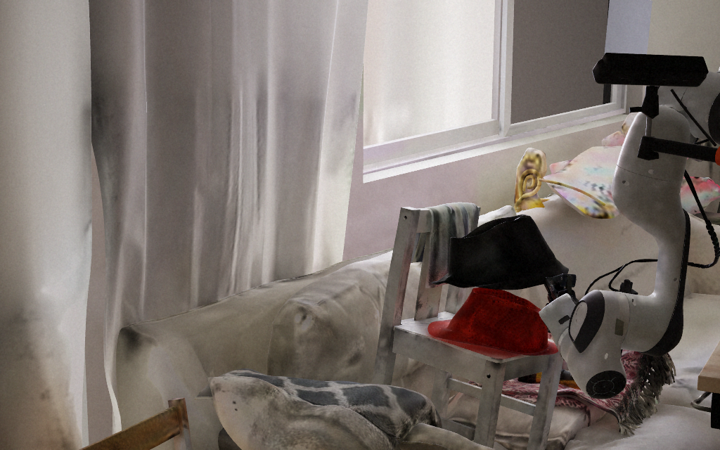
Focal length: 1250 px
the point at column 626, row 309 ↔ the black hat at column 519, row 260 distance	0.34 m.
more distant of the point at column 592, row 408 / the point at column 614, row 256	The point at column 614, row 256.
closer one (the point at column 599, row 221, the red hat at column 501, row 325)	The red hat at column 501, row 325.
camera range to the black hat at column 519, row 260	2.39 m.
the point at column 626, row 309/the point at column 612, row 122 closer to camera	The point at column 626, row 309.
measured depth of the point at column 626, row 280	2.23 m.
